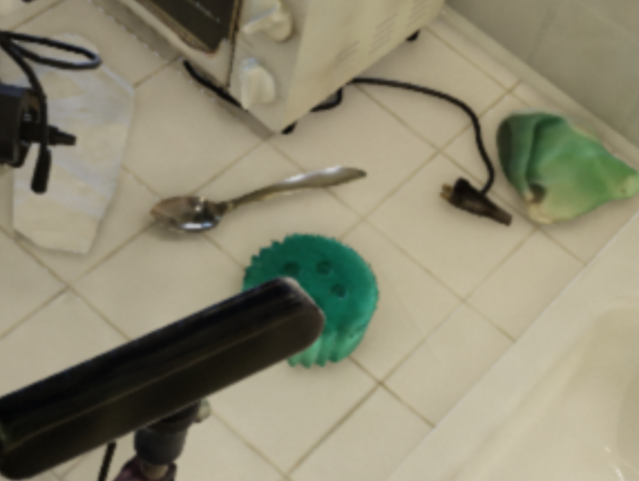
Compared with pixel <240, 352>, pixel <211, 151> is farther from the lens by 450 mm.
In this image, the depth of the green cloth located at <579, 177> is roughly 1085 mm.
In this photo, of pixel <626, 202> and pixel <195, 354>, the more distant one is pixel <626, 202>.
